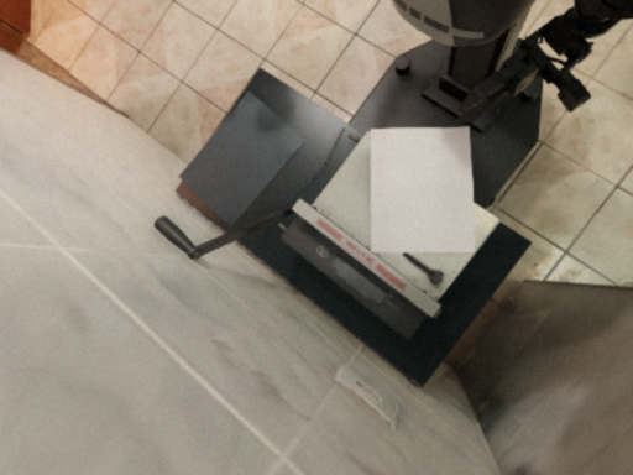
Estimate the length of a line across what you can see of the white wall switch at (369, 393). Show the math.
True size ≈ 11.7 cm
Edge pixels: (339, 368), (395, 415)
Size in the image = √((395 - 339)² + (415 - 368)²) = 73 px
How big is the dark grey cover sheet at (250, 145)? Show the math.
True size ≈ 30.0 cm
Edge pixels: (204, 201), (277, 115)
Size in the image = √((277 - 204)² + (201 - 115)²) = 113 px
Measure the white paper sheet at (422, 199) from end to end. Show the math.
True size ≈ 27.7 cm
Edge pixels: (422, 127), (422, 252)
Size in the image = 252 - 127 = 125 px
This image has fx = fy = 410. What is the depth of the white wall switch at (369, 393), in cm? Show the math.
Distance from the camera = focal length · true size / size in the image = 410 · 11.7 / 73 = 65.7 cm
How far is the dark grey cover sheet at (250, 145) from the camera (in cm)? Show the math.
Distance from the camera = focal length · true size / size in the image = 410 · 30.0 / 113 = 108.8 cm
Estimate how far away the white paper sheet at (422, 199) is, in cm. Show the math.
Distance from the camera = focal length · true size / size in the image = 410 · 27.7 / 125 = 90.9 cm
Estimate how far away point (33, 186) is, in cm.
57.7
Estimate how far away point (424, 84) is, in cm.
146.4
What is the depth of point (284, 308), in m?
0.84
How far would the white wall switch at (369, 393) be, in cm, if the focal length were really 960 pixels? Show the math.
Distance from the camera = focal length · true size / size in the image = 960 · 11.7 / 73 = 153.9 cm
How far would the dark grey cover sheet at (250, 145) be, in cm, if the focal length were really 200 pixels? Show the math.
Distance from the camera = focal length · true size / size in the image = 200 · 30.0 / 113 = 53.1 cm
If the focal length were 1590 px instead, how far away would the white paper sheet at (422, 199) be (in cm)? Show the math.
Distance from the camera = focal length · true size / size in the image = 1590 · 27.7 / 125 = 352.3 cm
